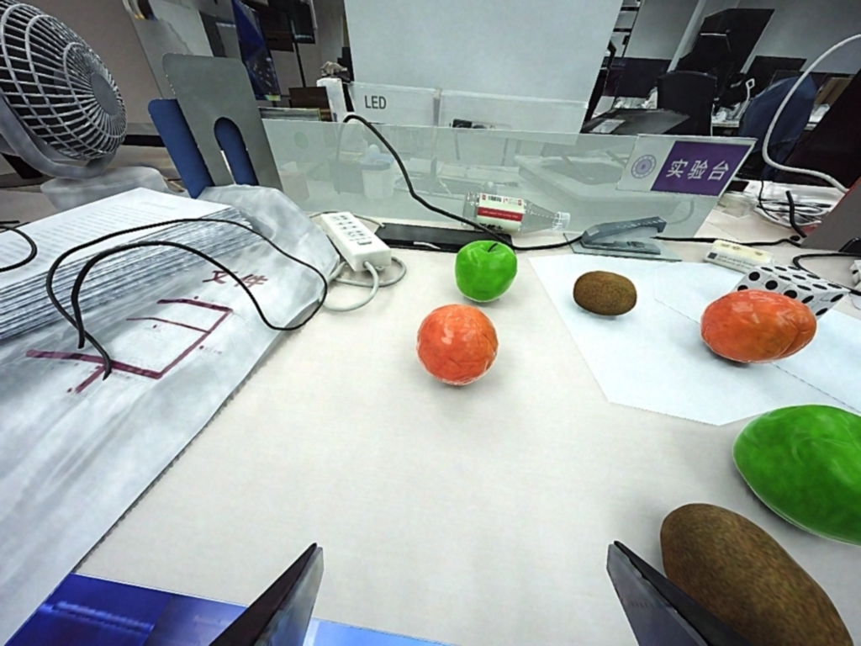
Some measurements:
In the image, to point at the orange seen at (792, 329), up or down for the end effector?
up
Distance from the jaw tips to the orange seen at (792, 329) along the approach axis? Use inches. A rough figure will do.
7
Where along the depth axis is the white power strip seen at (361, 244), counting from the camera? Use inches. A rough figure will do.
16
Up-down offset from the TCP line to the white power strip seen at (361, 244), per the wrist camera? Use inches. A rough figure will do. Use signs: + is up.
+5
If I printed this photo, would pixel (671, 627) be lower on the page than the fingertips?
yes
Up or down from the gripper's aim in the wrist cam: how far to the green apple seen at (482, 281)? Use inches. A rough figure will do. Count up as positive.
+3
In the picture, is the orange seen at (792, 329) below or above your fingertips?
above
